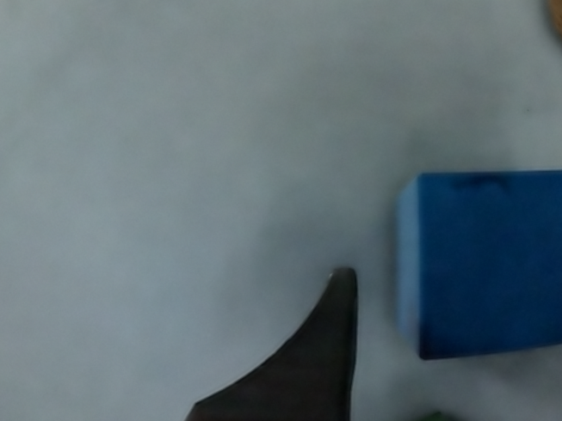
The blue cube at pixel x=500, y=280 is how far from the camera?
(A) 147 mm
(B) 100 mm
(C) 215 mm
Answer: (B)
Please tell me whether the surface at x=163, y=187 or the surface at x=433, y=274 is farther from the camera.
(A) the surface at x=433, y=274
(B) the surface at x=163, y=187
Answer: (B)
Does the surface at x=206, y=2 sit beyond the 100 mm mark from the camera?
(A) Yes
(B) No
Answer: (A)
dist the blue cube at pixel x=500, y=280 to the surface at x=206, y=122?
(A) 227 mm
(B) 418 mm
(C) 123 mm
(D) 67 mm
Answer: (C)
